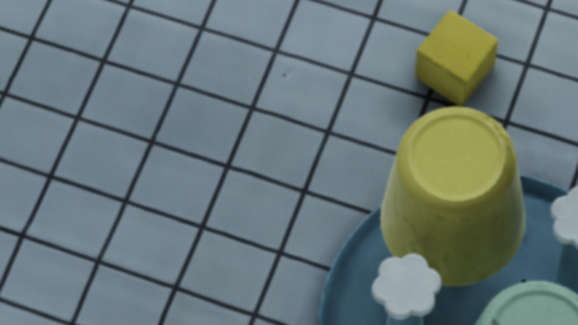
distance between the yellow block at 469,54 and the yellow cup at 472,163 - 14.9 centimetres.
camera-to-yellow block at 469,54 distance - 97.2 centimetres.
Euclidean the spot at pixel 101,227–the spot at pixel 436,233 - 22.3 centimetres.
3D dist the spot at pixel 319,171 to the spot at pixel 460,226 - 16.3 centimetres.
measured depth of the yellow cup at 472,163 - 83.6 centimetres.
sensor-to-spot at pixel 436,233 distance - 84.9 centimetres.
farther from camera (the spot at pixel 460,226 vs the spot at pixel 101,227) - The spot at pixel 101,227.
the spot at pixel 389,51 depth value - 101.4 centimetres.
